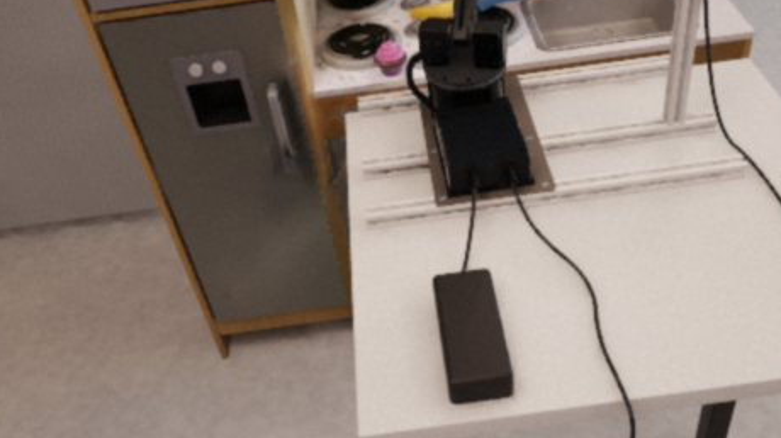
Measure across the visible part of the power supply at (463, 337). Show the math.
True size ≈ 5.7 cm
Edges: (440, 341), (503, 331)
Size in pixels = √((503 - 440)² + (341 - 331)²) = 64 px
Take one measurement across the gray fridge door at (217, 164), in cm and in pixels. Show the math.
True size ≈ 25.4 cm
Edges: (159, 179), (308, 143)
Size in pixels = √((308 - 159)² + (179 - 143)²) = 153 px
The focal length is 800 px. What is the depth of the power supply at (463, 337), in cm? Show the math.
Distance = focal length · true size / size in pixels = 800 · 5.7 / 64 = 71.2 cm
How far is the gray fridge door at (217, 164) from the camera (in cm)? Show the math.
Distance = focal length · true size / size in pixels = 800 · 25.4 / 153 = 132.8 cm
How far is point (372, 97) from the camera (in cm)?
104.7
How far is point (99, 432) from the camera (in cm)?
152.6
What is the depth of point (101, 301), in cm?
179.0
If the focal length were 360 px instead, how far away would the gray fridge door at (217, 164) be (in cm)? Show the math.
Distance = focal length · true size / size in pixels = 360 · 25.4 / 153 = 59.8 cm
